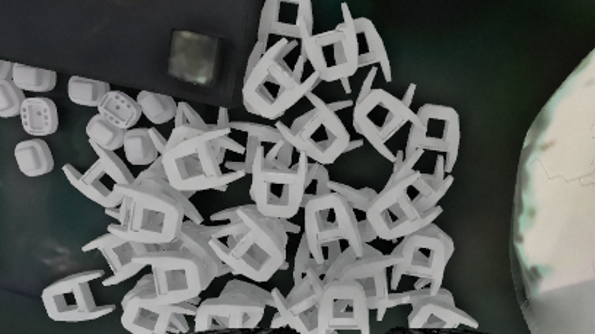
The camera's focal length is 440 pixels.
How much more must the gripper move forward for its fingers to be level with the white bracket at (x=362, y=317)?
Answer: 0.6 centimetres along the approach axis.
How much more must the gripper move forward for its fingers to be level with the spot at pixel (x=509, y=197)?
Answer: 2.2 centimetres along the approach axis.
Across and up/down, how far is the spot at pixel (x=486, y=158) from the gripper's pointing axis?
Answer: You'd move 6.7 centimetres to the right and 7.4 centimetres up.
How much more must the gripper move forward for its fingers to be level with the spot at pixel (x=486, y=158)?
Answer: 1.8 centimetres along the approach axis.
